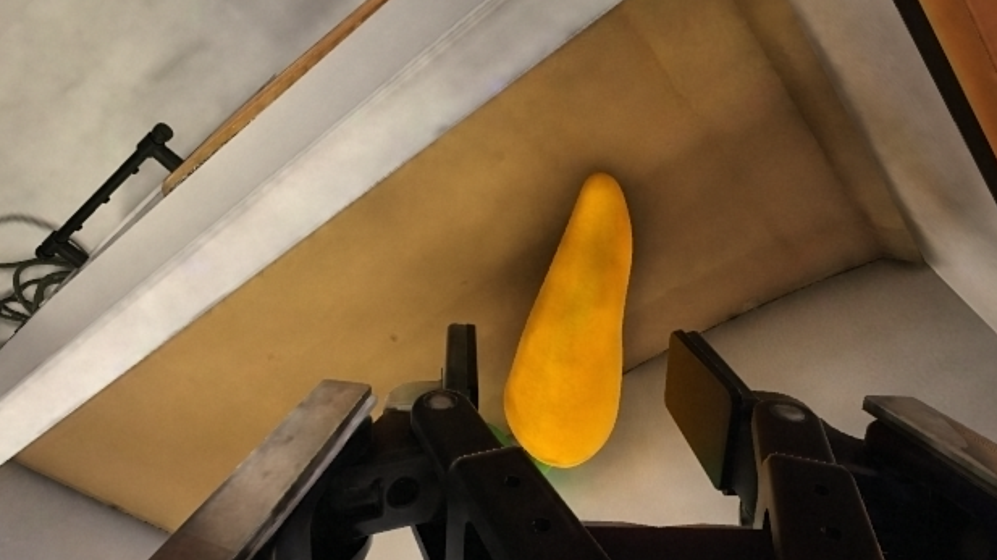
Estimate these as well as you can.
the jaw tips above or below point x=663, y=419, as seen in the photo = above
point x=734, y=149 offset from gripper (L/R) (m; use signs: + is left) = -0.051
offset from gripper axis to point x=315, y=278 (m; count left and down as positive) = [+0.076, -0.006]
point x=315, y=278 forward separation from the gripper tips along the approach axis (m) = 0.041
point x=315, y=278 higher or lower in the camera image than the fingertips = higher
